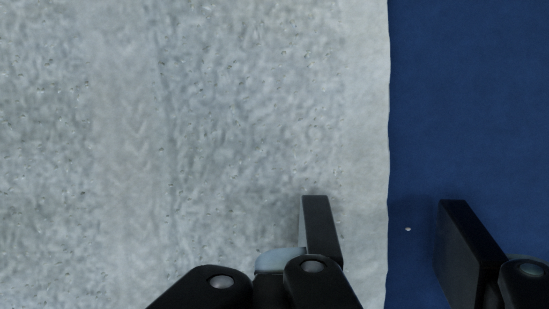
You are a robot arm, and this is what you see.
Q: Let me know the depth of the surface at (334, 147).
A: about 17.2 cm
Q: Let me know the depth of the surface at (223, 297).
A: about 11.3 cm
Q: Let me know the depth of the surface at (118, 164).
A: about 17.0 cm
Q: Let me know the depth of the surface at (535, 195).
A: about 17.9 cm
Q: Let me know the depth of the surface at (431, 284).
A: about 18.6 cm
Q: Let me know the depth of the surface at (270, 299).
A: about 12.3 cm
